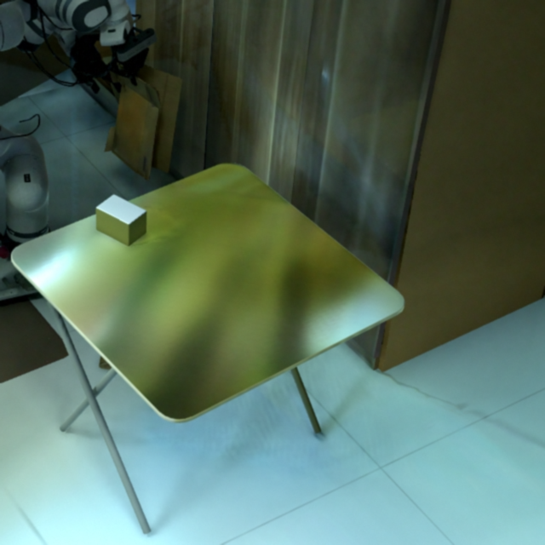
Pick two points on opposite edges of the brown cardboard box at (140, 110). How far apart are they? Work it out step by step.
True span ≈ 29.8 cm
Edges: (132, 170), (147, 65)
Span in the image = √((147 - 132)² + (170 - 65)²) = 106 px
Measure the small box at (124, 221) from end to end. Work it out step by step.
True span ≈ 13.2 cm
Edges: (96, 207), (146, 233)
Span in the image = √((146 - 96)² + (233 - 207)²) = 56 px
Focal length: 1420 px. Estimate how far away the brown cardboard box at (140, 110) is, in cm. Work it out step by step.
Distance from the camera = focal length · true span / span in the image = 1420 · 29.8 / 106 = 399.2 cm
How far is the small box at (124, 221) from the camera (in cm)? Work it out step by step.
Distance from the camera = focal length · true span / span in the image = 1420 · 13.2 / 56 = 334.7 cm
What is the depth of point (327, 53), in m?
3.400
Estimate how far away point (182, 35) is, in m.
3.943
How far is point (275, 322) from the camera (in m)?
3.123
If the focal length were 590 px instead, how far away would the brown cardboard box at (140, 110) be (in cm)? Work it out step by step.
Distance from the camera = focal length · true span / span in the image = 590 · 29.8 / 106 = 165.9 cm
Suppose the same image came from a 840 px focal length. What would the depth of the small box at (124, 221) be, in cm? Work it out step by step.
Distance from the camera = focal length · true span / span in the image = 840 · 13.2 / 56 = 198.0 cm
